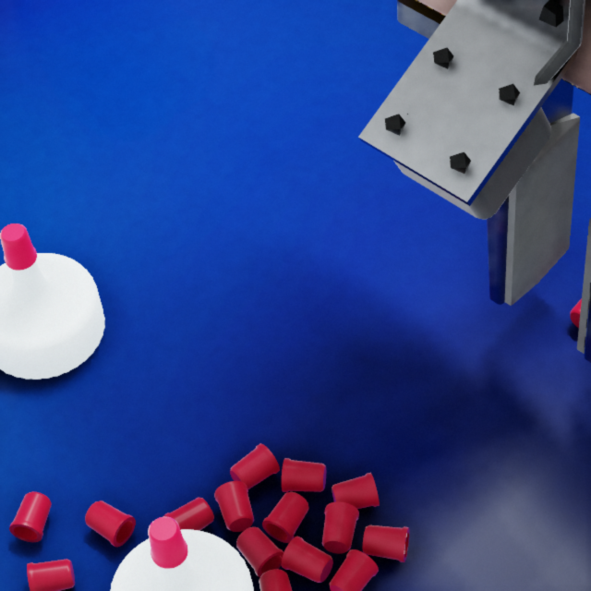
| the spot at pixel [259, 358] depth (from camera) | 44.5 centimeters. |
| the spot at pixel [63, 208] camera range | 48.4 centimeters. |
| real distance the spot at pixel [63, 208] to the spot at pixel [275, 114] | 6.8 centimeters. |
| direct distance the spot at pixel [38, 446]–the spot at pixel [499, 536] | 11.8 centimeters. |
